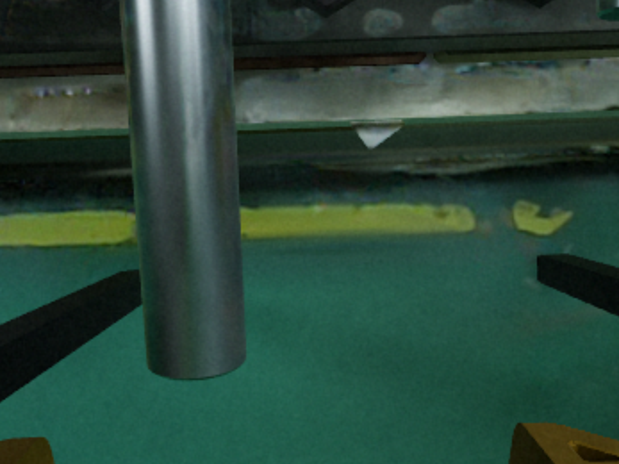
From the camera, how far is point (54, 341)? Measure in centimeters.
66.7 cm

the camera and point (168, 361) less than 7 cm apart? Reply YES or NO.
NO

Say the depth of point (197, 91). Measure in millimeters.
155 mm

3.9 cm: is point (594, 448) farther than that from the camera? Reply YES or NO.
YES

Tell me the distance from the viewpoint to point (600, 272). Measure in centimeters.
84.2 cm

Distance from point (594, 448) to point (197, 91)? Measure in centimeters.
10.8 cm

